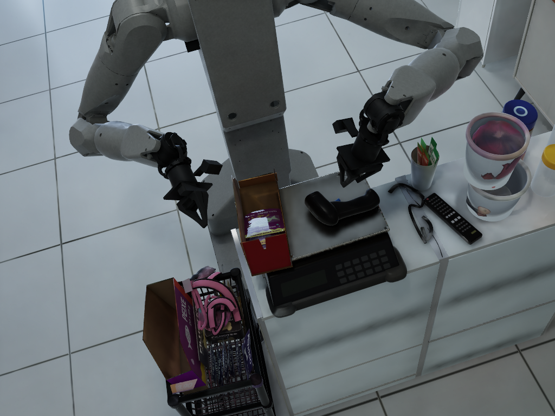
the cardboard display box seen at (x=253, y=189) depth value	5.1 feet
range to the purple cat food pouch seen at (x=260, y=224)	4.6 feet
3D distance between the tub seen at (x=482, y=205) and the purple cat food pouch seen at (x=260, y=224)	1.9 feet
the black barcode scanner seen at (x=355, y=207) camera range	4.7 feet
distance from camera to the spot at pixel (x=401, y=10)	4.7 feet
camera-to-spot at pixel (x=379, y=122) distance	3.7 feet
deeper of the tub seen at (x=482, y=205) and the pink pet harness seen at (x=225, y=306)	the pink pet harness
